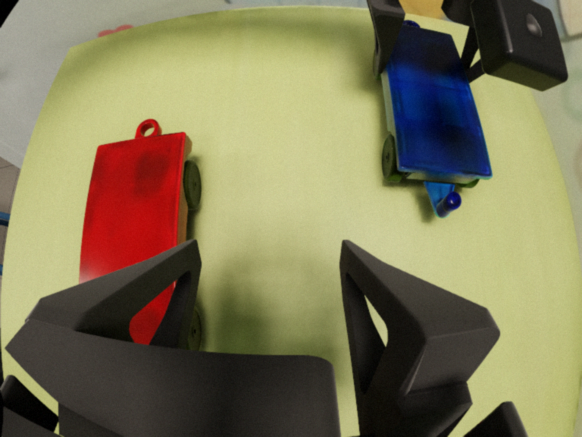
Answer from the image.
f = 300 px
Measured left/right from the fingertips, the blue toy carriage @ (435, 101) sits 11.7cm right.
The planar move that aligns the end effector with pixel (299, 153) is 1.6cm right and 0.5cm up.
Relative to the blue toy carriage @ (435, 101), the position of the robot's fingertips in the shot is lower.
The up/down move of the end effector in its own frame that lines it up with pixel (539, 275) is 6.7cm down.
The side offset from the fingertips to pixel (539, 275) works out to 23.4cm right.
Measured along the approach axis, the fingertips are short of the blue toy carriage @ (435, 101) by 10.6cm.
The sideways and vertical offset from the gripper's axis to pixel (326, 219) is 3.6cm right and 3.2cm down.
